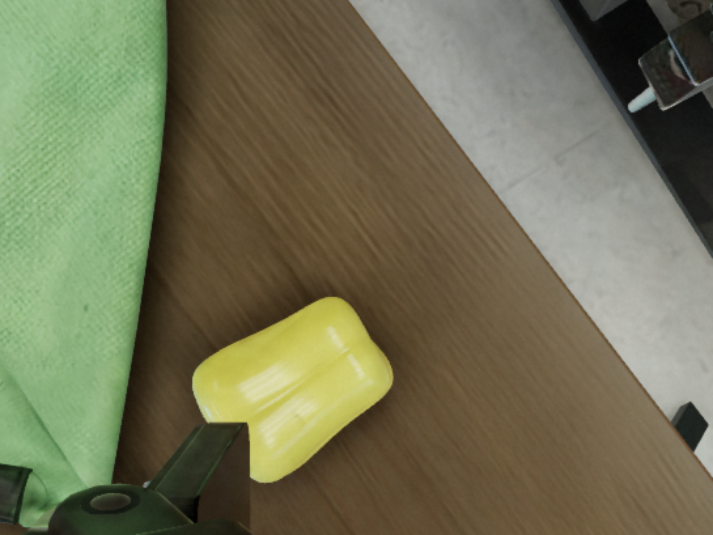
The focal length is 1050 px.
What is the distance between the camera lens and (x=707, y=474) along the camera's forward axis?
1.138 ft

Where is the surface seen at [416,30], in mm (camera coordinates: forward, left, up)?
(1044, -60, 236)

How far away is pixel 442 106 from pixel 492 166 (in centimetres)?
7.8

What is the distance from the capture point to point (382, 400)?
1.169ft

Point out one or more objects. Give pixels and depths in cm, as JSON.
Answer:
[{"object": "yellow pepper", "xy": [260, 379], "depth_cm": 31.7}]

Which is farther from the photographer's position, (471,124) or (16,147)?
(471,124)

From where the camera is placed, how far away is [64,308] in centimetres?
35.5

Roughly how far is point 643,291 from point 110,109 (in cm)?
77.6

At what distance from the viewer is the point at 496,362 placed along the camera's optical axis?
0.35 metres

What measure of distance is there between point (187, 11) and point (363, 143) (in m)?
0.07

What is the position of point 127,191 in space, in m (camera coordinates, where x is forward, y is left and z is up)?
(0.350, 0.075, 0.025)

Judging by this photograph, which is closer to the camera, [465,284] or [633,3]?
[465,284]

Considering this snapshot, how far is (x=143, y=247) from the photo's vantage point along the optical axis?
1.152ft

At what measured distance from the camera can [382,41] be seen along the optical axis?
3.439 ft

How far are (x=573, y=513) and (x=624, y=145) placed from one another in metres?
0.73

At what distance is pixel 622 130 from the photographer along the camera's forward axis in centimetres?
102.6

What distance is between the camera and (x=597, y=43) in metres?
0.99
